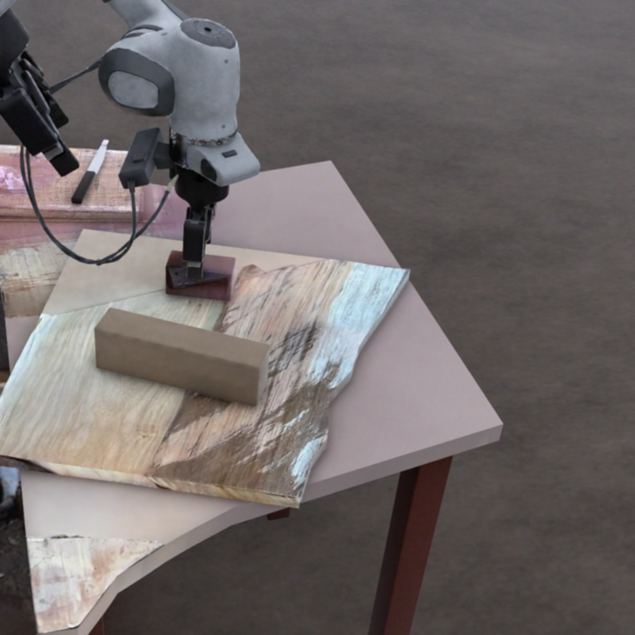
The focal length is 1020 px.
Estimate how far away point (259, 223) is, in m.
1.689
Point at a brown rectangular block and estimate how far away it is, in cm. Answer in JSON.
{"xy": [187, 350], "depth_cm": 127.8}
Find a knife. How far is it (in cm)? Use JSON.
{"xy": [88, 180], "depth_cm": 169.1}
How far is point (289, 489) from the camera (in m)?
1.198
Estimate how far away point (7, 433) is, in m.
1.228
